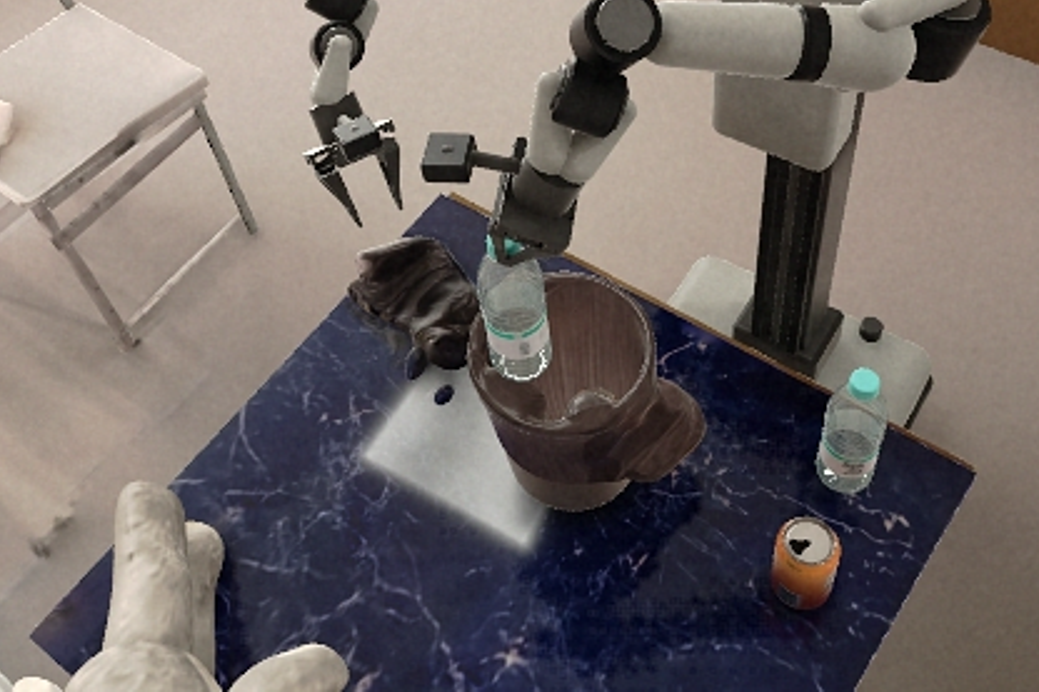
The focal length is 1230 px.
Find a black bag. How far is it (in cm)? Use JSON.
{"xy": [433, 313], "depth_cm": 164.2}
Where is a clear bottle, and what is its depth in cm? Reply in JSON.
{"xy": [852, 423], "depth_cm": 131.9}
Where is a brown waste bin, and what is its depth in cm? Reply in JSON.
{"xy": [540, 493], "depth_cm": 145.0}
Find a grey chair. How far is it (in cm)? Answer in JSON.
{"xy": [68, 103], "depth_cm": 242.5}
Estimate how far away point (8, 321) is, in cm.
276.6
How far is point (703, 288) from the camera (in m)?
2.34
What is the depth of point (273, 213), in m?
2.86
